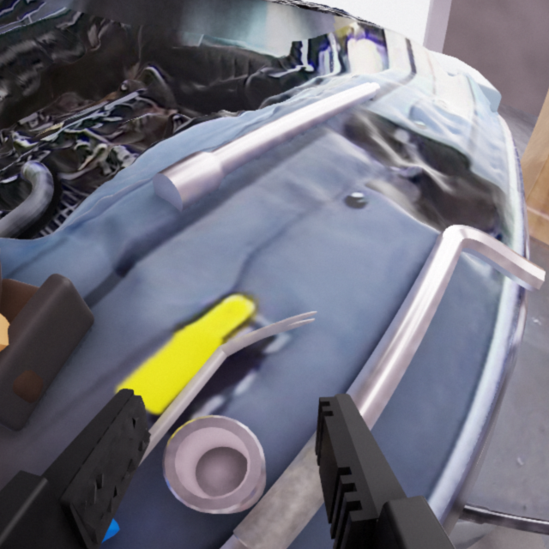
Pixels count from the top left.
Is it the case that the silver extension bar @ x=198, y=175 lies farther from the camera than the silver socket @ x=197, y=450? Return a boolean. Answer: True
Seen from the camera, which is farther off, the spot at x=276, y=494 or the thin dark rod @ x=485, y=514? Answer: The thin dark rod @ x=485, y=514.
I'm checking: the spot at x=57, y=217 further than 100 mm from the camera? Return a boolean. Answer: True
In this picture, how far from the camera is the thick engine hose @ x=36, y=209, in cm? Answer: Around 28.7 cm.
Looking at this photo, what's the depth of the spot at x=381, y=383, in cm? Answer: Around 10.6 cm.
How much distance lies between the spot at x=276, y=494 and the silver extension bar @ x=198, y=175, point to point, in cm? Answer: Around 13.6 cm.
